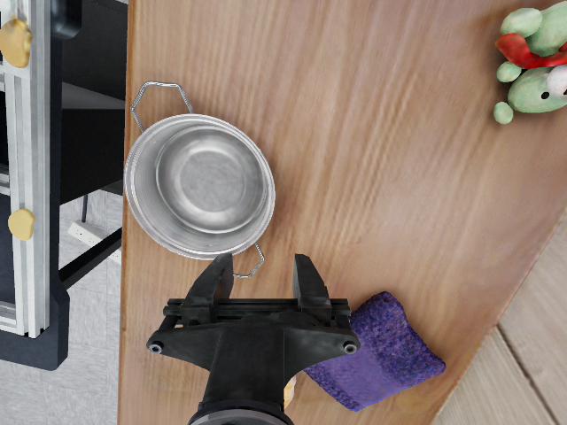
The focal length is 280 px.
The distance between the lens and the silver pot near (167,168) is 208 mm.
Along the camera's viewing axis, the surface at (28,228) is 255 mm out.
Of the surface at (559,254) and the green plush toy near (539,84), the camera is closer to the green plush toy near (539,84).
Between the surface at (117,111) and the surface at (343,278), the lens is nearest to the surface at (343,278).
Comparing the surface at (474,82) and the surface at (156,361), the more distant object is the surface at (156,361).
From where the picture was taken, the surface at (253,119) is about 196 mm away.
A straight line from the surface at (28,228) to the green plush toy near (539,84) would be 406 mm long.
